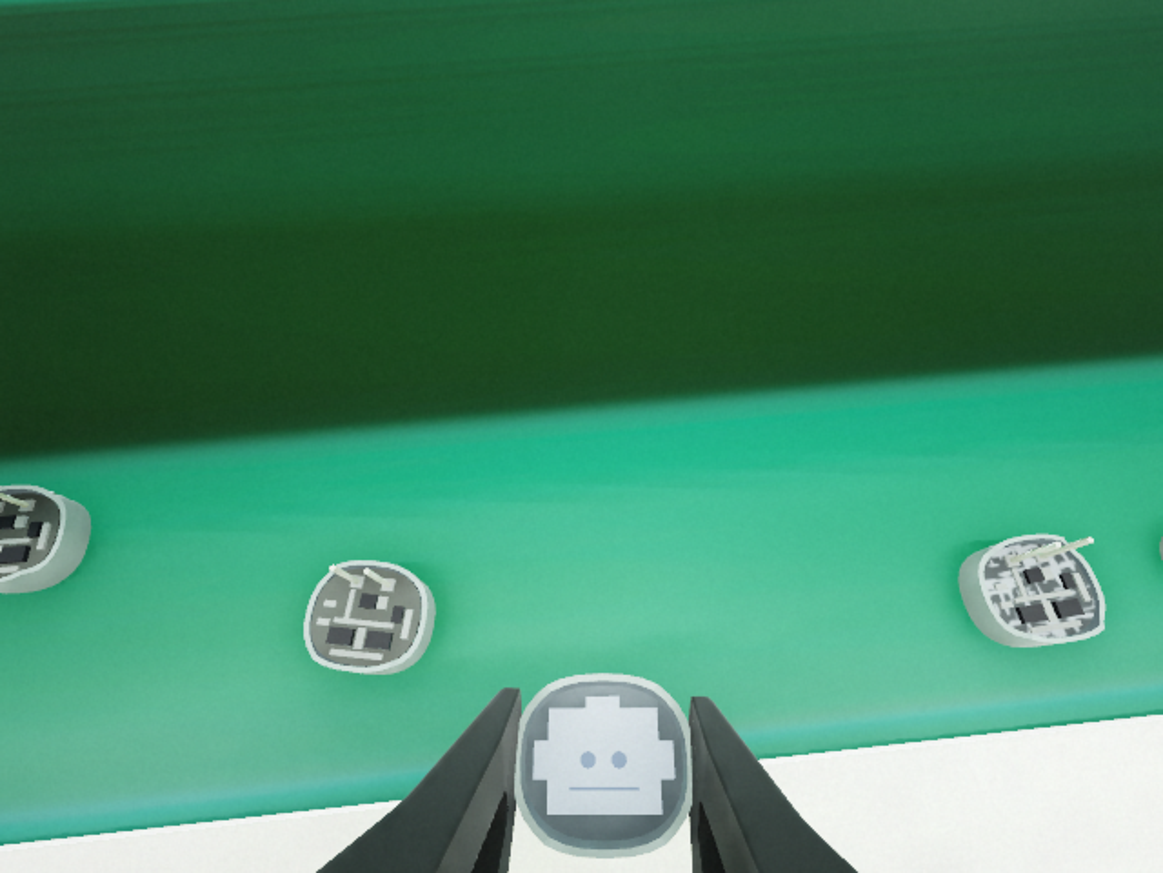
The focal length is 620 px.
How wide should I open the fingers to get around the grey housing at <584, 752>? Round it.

Approx. 0.03 m

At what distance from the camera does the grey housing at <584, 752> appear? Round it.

Approx. 0.10 m

